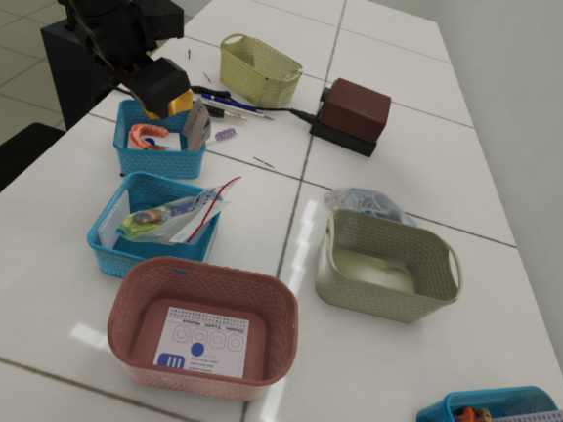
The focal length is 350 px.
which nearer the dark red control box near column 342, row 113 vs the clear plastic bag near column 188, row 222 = The clear plastic bag
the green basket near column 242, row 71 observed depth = 0.783 m
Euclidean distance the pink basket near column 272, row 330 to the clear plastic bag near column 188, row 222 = 0.184 m
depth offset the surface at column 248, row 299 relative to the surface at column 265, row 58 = -0.415 m
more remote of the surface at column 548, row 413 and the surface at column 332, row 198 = The surface at column 332, row 198
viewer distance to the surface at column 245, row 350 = 0.443 m
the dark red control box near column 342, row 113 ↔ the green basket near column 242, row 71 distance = 0.247 m
